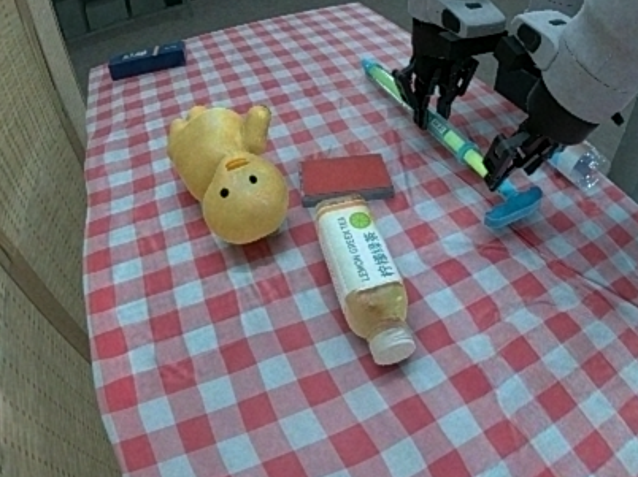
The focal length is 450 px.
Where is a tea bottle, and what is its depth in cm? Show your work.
Location: (354, 260)
Opposite edges: (331, 276), (391, 256)
Size in the image = sqrt((391 - 331)^2 + (276 - 256)^2) = 63 px
True size: about 6.1 cm
Distance from the camera = focal length * true size / size in the image = 450 * 6.1 / 63 = 43.6 cm
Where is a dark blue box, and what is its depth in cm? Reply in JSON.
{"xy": [156, 61], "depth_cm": 84.2}
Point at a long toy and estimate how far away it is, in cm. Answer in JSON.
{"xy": [524, 200], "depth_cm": 51.2}
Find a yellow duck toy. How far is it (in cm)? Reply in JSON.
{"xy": [229, 145], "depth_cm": 50.2}
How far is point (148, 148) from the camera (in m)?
0.661
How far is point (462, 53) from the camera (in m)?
0.481
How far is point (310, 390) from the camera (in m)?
0.388
